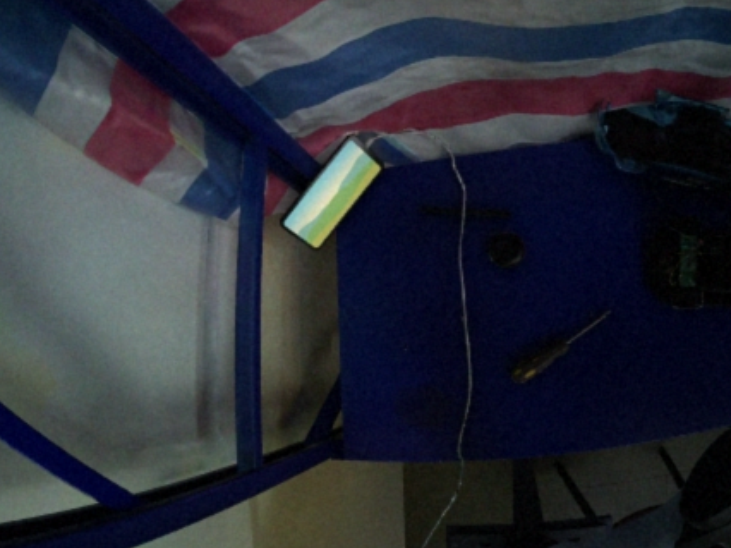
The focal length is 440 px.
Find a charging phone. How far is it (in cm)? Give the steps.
Location: (354, 172)
Opposite edges: (296, 238), (368, 147)
Apparent size = √((368 - 296)² + (238 - 147)²) = 116 px
Physical size ≈ 16.0 cm
Depth = focal length × physical size / apparent size = 440 × 16.0 / 116 = 60.7 cm
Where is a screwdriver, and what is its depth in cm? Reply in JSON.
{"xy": [546, 354], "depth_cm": 48.8}
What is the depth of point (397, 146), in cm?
65.7
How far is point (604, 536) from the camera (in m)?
0.27
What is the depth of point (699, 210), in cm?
47.7
